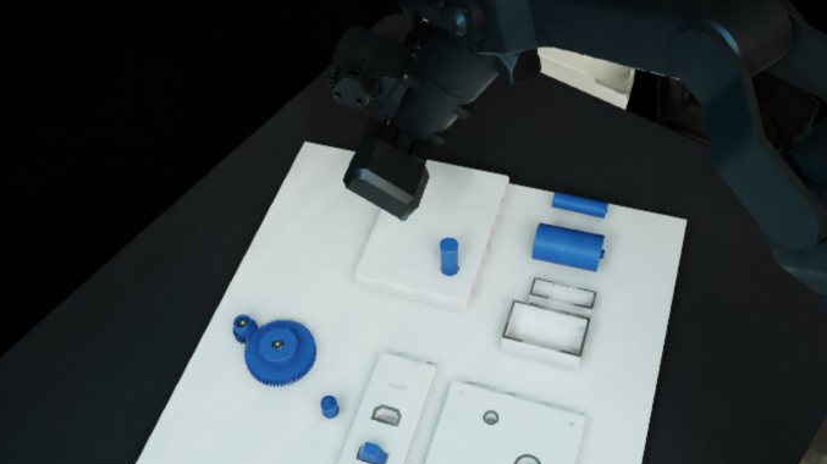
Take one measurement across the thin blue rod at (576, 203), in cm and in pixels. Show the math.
Physical span ≈ 5.0 cm
Opposite edges: (552, 199), (606, 210)
Apparent span = sqrt((606 - 552)^2 + (210 - 199)^2) = 55 px
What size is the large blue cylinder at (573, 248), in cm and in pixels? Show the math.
Physical span ≈ 6.0 cm
Opposite edges: (533, 240), (603, 254)
Apparent span = sqrt((603 - 533)^2 + (254 - 240)^2) = 71 px
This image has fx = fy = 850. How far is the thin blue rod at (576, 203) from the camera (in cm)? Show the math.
Depth = focal length * physical span / apparent span = 850 * 5.0 / 55 = 77.3 cm
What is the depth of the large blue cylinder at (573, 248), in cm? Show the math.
Depth = focal length * physical span / apparent span = 850 * 6.0 / 71 = 71.8 cm
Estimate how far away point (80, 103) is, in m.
1.232
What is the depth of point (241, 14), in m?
1.430
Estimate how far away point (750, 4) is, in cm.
40.8
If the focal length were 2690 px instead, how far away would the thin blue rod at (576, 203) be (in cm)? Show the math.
Depth = focal length * physical span / apparent span = 2690 * 5.0 / 55 = 244.5 cm
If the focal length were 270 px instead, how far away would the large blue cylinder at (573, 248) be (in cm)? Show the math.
Depth = focal length * physical span / apparent span = 270 * 6.0 / 71 = 22.8 cm
